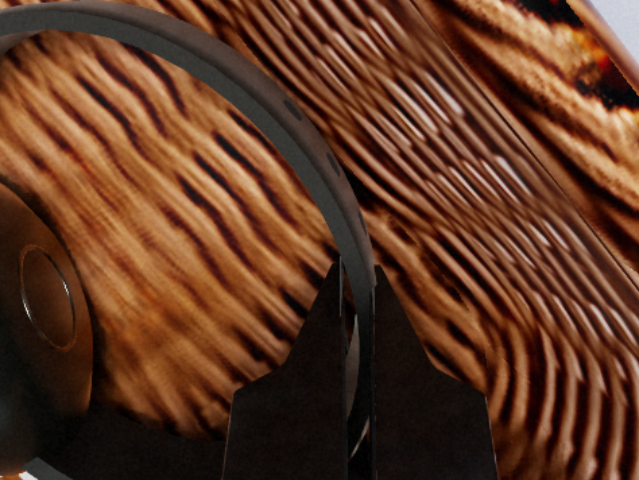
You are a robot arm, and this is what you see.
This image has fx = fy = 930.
Query: If I'm looking through this camera, how far away is the black wristwatch at 14,312, in centimetres? Leave out the unit.
Result: 12.9
Query: In this picture, how far from the camera is pixel 142,278, in centimetres? Leave out the unit.
Result: 15.7
Query: Estimate the camera's range to pixel 23,332. (in centimetres) Leave out the unit.
Result: 13.0
Query: From this vantage point, how far off is pixel 557,228, in centimetres? Leave out the unit.
Result: 11.5
Query: Let me know the depth of pixel 170,47. (in centimetres) Leave out the unit.
Result: 12.0
Query: Which is farther out, pixel 22,74 or pixel 328,178?
Result: pixel 22,74
